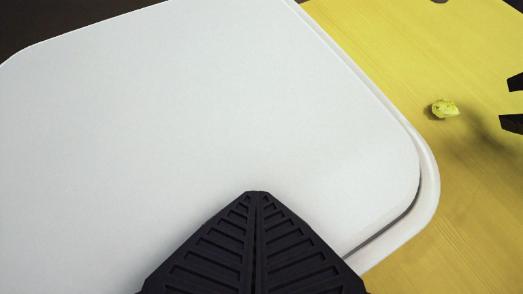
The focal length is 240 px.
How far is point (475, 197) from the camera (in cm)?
41.7
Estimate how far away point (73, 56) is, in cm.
14.8
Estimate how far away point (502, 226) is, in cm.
39.6
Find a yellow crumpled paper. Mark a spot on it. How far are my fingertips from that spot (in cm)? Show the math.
Where the fingertips would meet: pixel (256, 221), depth ≈ 9.5 cm
Yellow crumpled paper: pixel (440, 111), depth ≈ 46.4 cm
Ahead = object depth − fingertip depth = 46.4 − 9.5 = 36.9 cm
Right of the fingertips ≈ 34.7 cm
Down from the fingertips ≈ -9.8 cm
Distance = √(ahead² + right² + down²) = √(36.9² + 34.7² + (-9.8)²) = 51.6 cm
